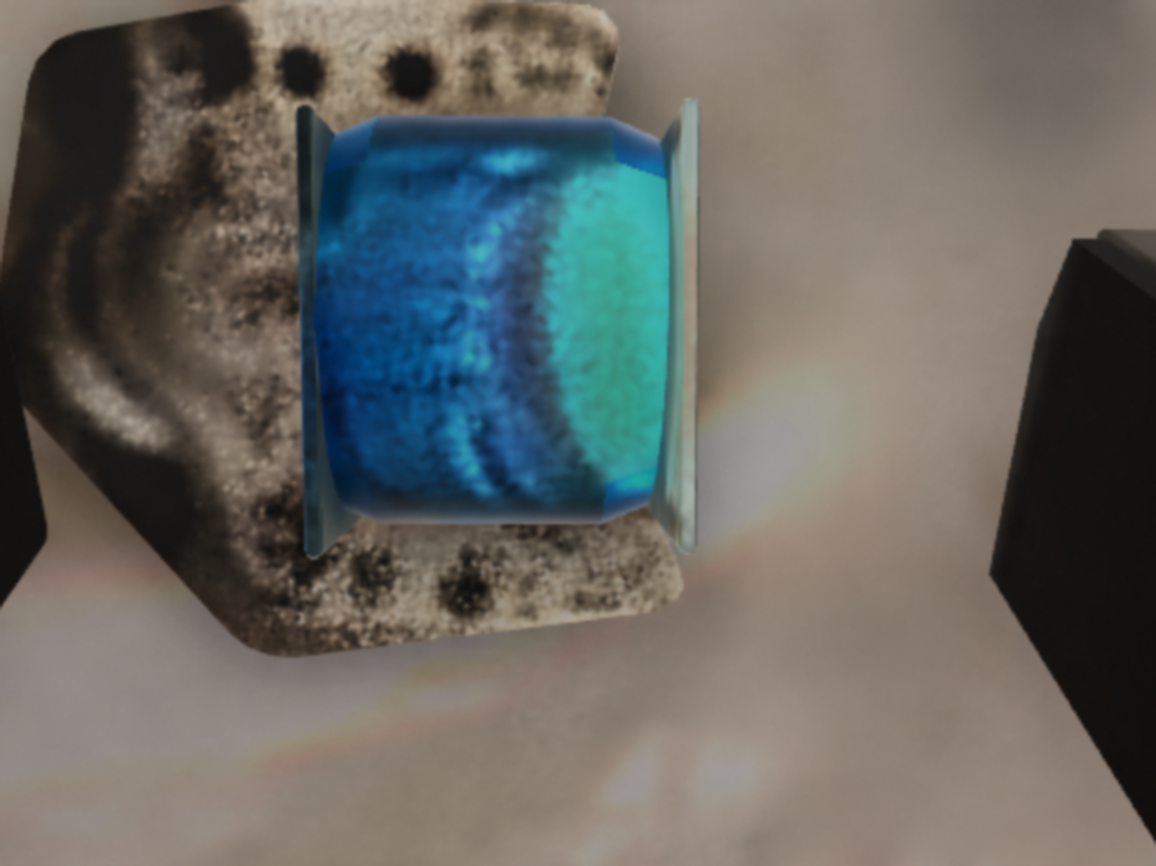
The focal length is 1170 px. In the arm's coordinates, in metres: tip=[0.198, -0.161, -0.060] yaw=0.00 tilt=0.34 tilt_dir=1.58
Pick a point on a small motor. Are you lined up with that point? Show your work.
Small motor: at (359, 438)
Where the gripper would land: (519, 386)
Gap right in the image ≈ -0.012 m
Gap up in the image ≈ -0.004 m
Image right, in the arm's axes = (cos(yaw), sin(yaw)) = (cos(0.00), sin(0.00)) = (1.000, 0.000)
Image up, in the arm's axes = (-sin(yaw), cos(yaw)) = (0.000, 1.000)
Move = gap right · image right + gap up · image up = -0.012 · (1.000, 0.000) + (-0.004) · (0.000, 1.000) = (-0.012, -0.004) m
Goal = tip + move = (0.198, -0.161) + (-0.012, -0.004) = (0.186, -0.165) m
Distance to move = √((-0.012)² + (-0.004)²) = 0.013 m
Lined up (within 0.02 m)? 0.013 < 0.02, so yes
